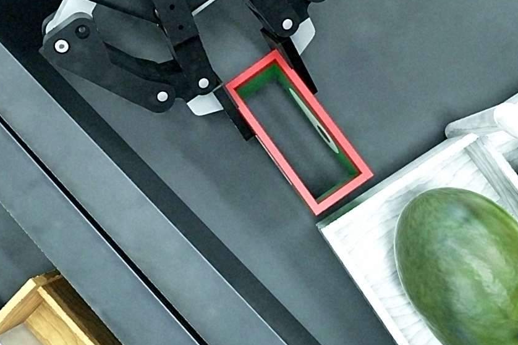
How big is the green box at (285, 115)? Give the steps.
Physical size ≈ 7.4 cm
Edges: (250, 67), (344, 196)
Size in the image = √((344 − 250)² + (196 − 67)²) = 160 px
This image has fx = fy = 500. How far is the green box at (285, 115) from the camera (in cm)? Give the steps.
Distance = focal length × physical size / size in the image = 500 × 7.4 / 160 = 23.1 cm
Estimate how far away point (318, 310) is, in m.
0.272
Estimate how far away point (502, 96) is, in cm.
27.4
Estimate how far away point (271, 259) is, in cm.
27.8
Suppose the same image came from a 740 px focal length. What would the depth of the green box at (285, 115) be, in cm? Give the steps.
Distance = focal length × physical size / size in the image = 740 × 7.4 / 160 = 34.2 cm
